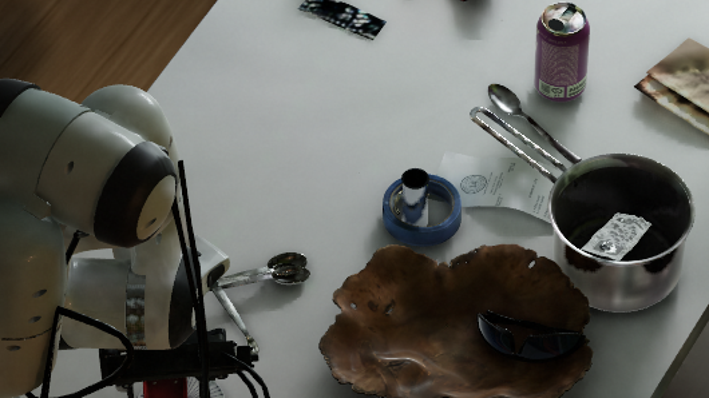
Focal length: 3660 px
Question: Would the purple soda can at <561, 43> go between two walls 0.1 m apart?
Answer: Yes.

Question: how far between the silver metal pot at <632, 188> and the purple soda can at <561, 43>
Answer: 0.21 m.

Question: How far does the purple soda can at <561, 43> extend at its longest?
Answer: 0.13 m.

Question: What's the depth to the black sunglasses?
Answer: 4.24 m.

